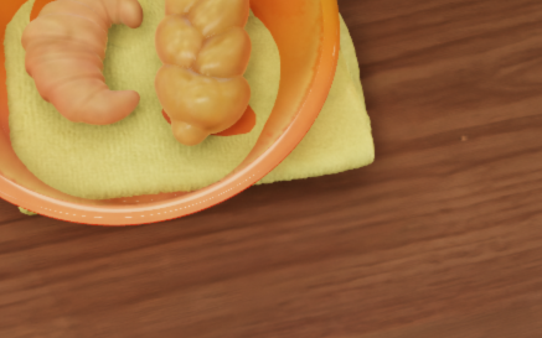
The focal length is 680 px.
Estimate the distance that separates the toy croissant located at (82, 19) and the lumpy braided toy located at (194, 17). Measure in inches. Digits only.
1.8
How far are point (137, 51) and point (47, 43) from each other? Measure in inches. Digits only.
1.6
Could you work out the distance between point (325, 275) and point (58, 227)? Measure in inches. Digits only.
4.4
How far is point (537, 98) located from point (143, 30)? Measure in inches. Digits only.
7.1
